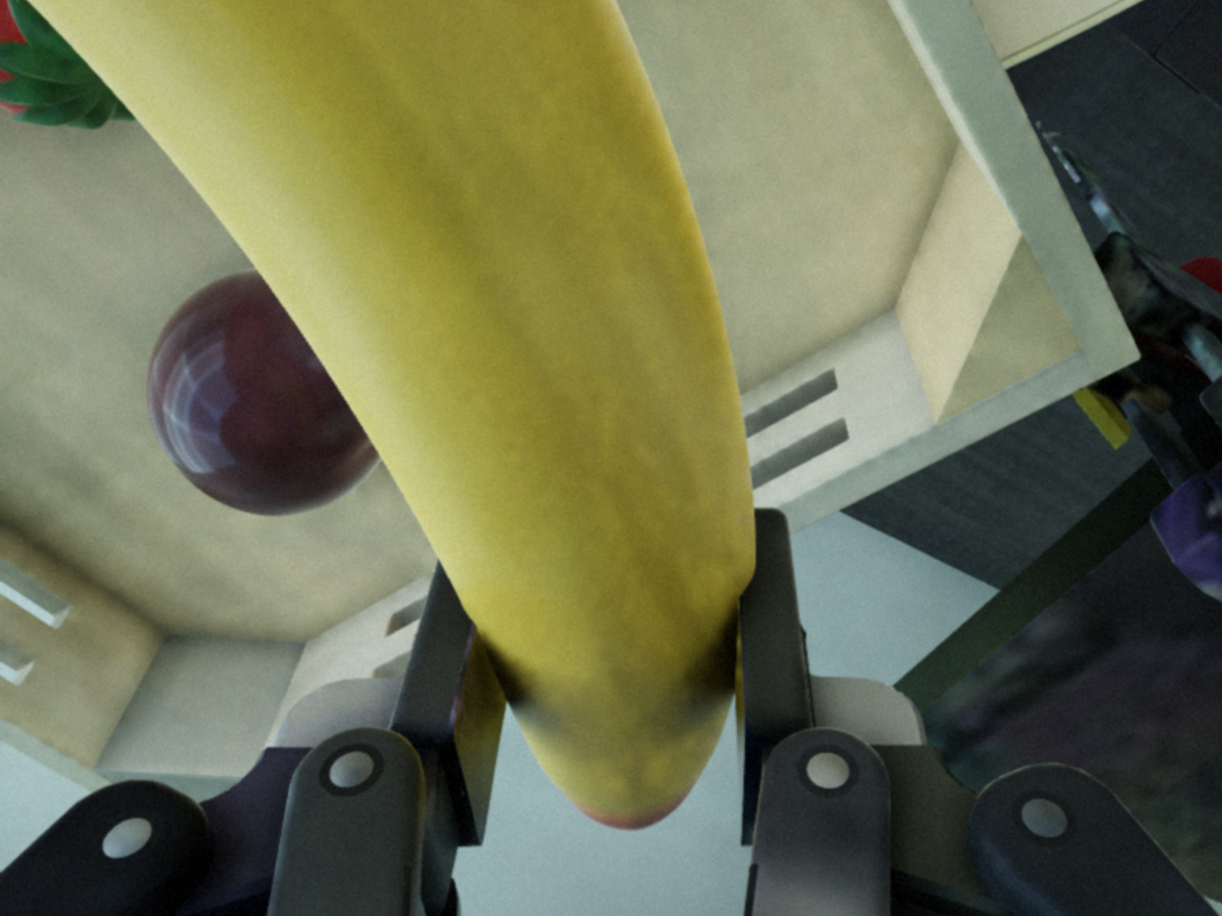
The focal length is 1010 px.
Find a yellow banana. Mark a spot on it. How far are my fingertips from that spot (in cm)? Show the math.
Where the fingertips would meet: pixel (622, 560), depth ~ 13.7 cm
Yellow banana: pixel (500, 98), depth ~ 7.3 cm
Ahead = object depth - fingertip depth = 7.3 - 13.7 = -6.4 cm
Right of the fingertips ~ -0.4 cm
Down from the fingertips ~ -3.9 cm
Total distance = sqrt(ahead**2 + right**2 + down**2) = sqrt((-6.4)**2 + (-0.4)**2 + (-3.9)**2) = 7.5 cm
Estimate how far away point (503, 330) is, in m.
0.080
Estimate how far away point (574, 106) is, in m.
0.077
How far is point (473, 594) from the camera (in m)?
0.104
